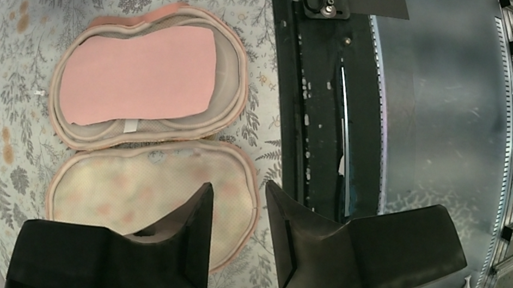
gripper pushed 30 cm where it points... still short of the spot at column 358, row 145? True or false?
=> false
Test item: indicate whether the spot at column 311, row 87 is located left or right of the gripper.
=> right
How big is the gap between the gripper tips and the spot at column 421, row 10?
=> 43.3 cm
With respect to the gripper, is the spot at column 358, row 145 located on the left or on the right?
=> right
